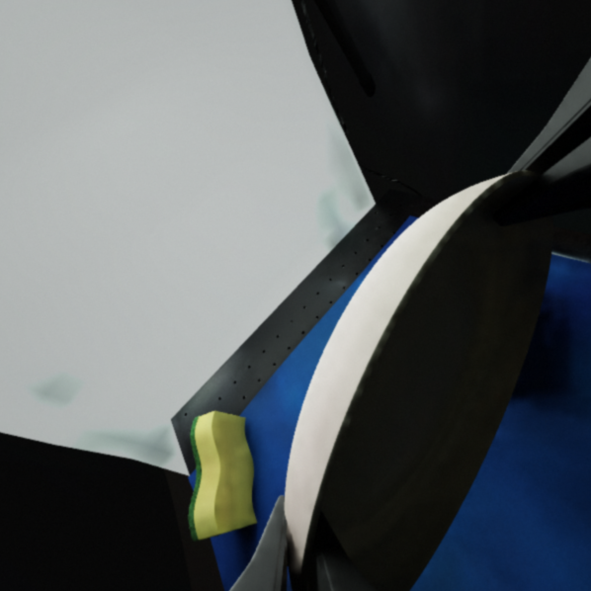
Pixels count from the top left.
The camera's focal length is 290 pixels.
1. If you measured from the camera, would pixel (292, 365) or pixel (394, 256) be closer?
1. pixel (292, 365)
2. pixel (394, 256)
2
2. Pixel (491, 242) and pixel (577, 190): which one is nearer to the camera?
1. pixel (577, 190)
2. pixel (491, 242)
1
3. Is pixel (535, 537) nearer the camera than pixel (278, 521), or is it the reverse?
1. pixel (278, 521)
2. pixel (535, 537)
1
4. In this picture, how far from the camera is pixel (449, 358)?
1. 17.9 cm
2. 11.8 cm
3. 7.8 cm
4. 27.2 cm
1
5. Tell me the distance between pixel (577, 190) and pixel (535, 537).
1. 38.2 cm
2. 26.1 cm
2
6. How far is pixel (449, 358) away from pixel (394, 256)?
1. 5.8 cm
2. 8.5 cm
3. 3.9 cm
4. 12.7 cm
4
